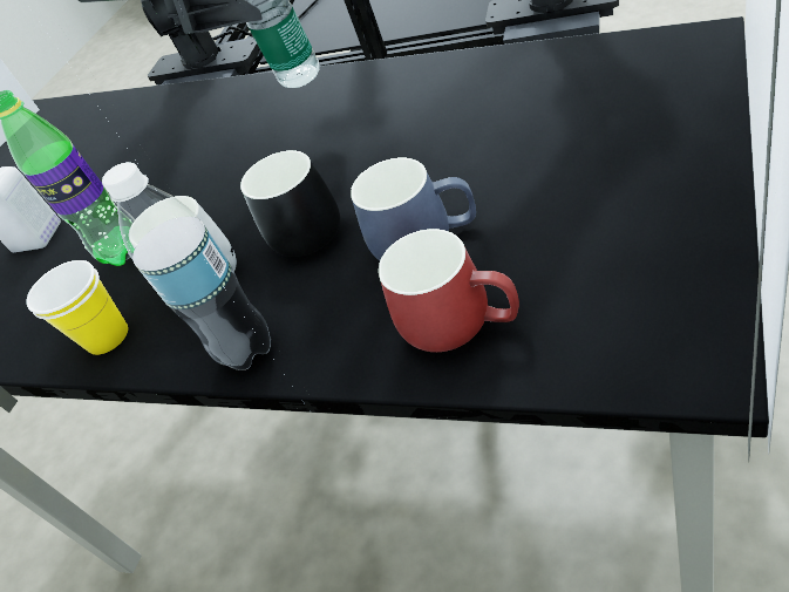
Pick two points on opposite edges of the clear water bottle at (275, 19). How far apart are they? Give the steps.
True span ≈ 5.7 cm
Endpoints: (251, 32), (294, 10)
Apparent span = √((294 − 251)² + (32 − 10)²) = 48 px
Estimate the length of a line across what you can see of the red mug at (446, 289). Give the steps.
True span ≈ 11.3 cm
Endpoints: (417, 231), (471, 338)
Apparent span = √((471 − 417)² + (338 − 231)²) = 120 px
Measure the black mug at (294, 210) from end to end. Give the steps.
True span ≈ 12.2 cm
Endpoints: (267, 155), (315, 251)
Apparent span = √((315 − 267)² + (251 − 155)²) = 107 px
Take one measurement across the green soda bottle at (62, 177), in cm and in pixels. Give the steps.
True span ≈ 6.0 cm
Endpoints: (42, 194), (84, 159)
Apparent span = √((84 − 42)² + (194 − 159)²) = 55 px
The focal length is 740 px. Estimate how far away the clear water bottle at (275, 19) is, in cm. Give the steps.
Depth = focal length × true span / apparent span = 740 × 5.7 / 48 = 87.9 cm
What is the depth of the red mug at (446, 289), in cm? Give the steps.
Depth = focal length × true span / apparent span = 740 × 11.3 / 120 = 69.7 cm
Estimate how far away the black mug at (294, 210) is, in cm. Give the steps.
Depth = focal length × true span / apparent span = 740 × 12.2 / 107 = 84.4 cm
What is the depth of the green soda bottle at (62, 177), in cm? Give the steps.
Depth = focal length × true span / apparent span = 740 × 6.0 / 55 = 80.7 cm
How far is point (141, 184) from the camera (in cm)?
60.9
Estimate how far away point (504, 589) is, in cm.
129.9
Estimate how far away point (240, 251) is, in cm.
89.3
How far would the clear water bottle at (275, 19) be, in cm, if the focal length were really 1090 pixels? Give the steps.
Depth = focal length × true span / apparent span = 1090 × 5.7 / 48 = 129.4 cm
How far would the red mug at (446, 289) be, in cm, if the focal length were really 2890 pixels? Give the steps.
Depth = focal length × true span / apparent span = 2890 × 11.3 / 120 = 272.1 cm
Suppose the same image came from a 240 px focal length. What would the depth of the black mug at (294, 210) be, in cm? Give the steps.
Depth = focal length × true span / apparent span = 240 × 12.2 / 107 = 27.4 cm
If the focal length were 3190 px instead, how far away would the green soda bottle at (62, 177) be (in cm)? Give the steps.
Depth = focal length × true span / apparent span = 3190 × 6.0 / 55 = 348.0 cm
